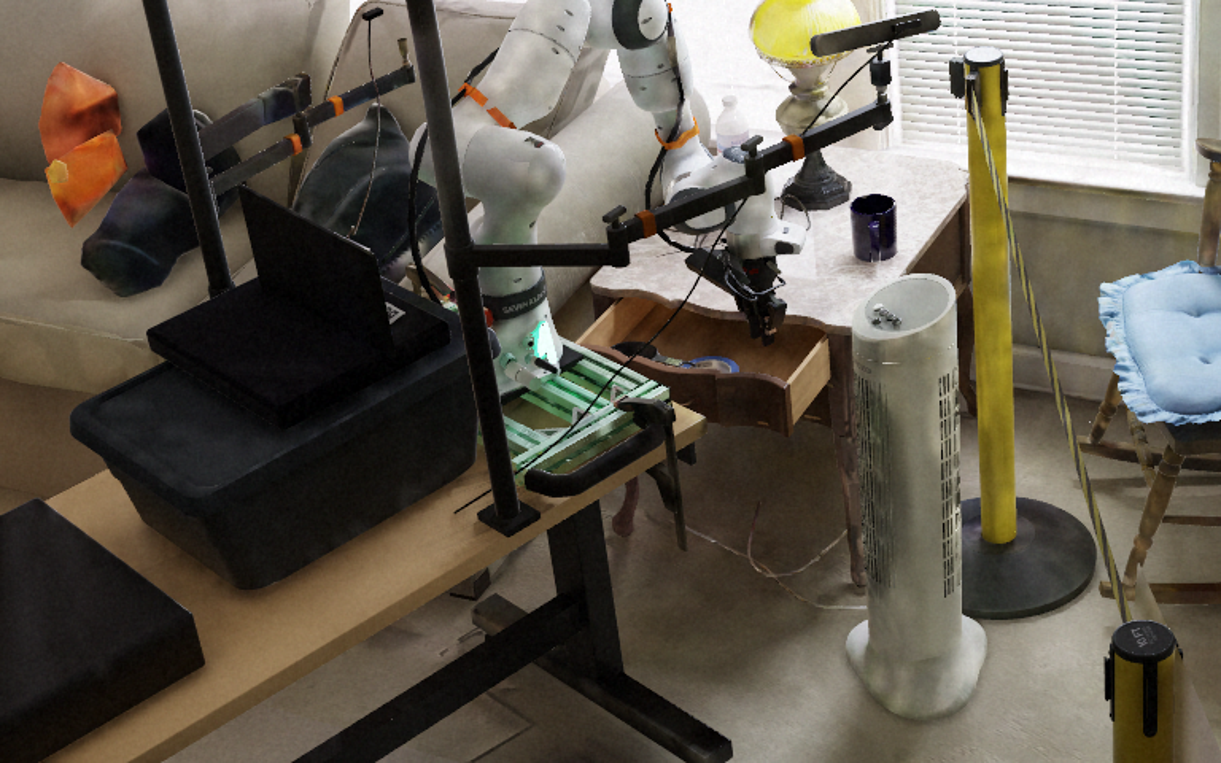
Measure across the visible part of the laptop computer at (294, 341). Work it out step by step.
True size ≈ 26.9 cm
Edge pixels: (252, 411), (355, 242)
Size in pixels = √((355 - 252)² + (411 - 242)²) = 198 px
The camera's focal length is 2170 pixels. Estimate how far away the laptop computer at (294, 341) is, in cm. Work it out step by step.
Distance from the camera = focal length × true size / size in pixels = 2170 × 26.9 / 198 = 294.8 cm
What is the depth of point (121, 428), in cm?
300.4
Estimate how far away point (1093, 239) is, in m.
4.24
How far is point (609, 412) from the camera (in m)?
3.19
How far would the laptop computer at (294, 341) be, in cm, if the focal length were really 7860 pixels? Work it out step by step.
Distance from the camera = focal length × true size / size in pixels = 7860 × 26.9 / 198 = 1067.8 cm
